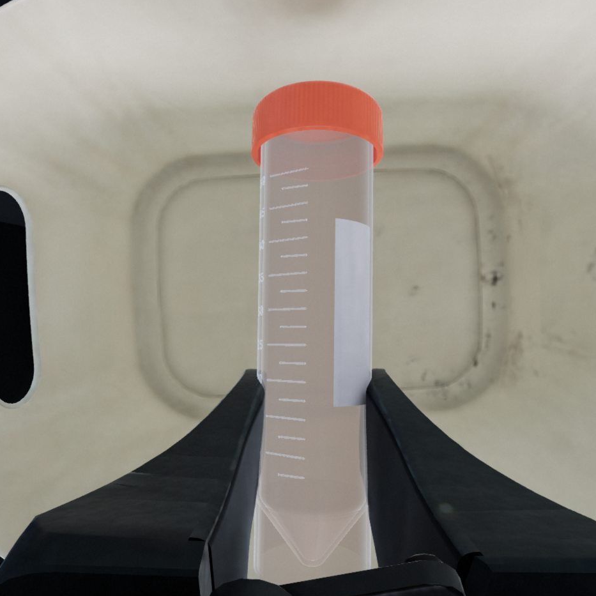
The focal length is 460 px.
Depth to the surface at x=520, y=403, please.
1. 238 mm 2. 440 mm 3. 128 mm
1
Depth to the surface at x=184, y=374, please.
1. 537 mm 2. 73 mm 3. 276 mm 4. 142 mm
3
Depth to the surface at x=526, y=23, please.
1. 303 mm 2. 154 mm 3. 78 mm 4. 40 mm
2
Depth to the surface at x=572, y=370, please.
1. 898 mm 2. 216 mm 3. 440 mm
2
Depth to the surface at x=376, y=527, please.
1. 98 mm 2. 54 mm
1
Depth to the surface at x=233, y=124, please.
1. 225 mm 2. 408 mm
1
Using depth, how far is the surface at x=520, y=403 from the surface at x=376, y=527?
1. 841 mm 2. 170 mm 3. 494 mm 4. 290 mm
2
